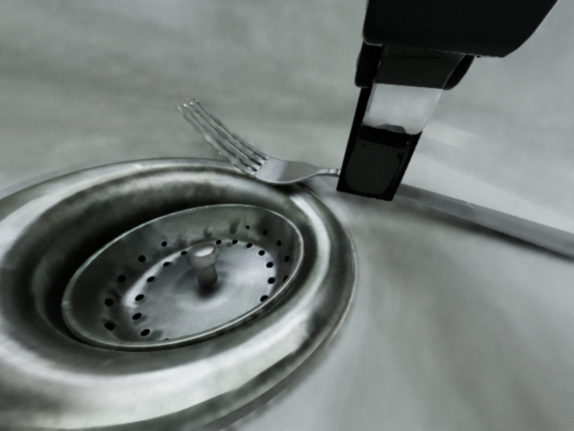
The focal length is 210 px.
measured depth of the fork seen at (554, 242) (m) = 0.087
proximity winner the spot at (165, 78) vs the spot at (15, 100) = spot at (15, 100)
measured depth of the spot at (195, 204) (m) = 0.117
